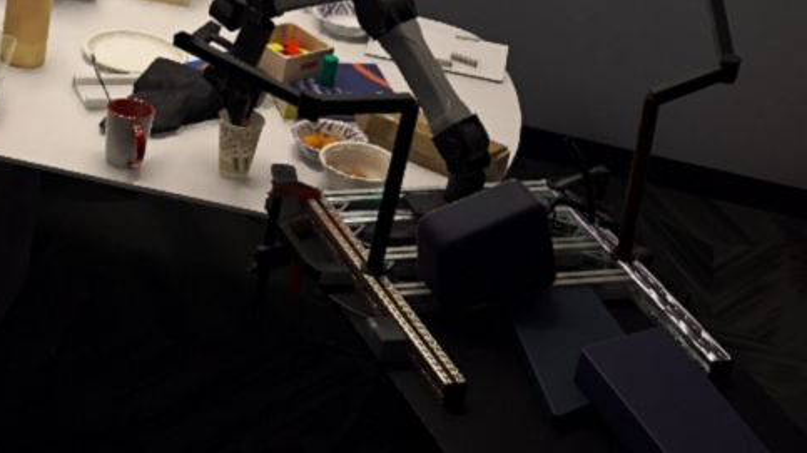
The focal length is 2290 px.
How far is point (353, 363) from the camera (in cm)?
518.2
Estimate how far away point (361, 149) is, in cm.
429.5
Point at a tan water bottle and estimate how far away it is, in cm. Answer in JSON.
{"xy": [24, 22], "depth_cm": 446.9}
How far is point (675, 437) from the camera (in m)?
3.298
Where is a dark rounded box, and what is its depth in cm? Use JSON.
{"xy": [453, 264], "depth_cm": 361.3}
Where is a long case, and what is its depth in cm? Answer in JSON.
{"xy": [645, 366], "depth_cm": 345.4}
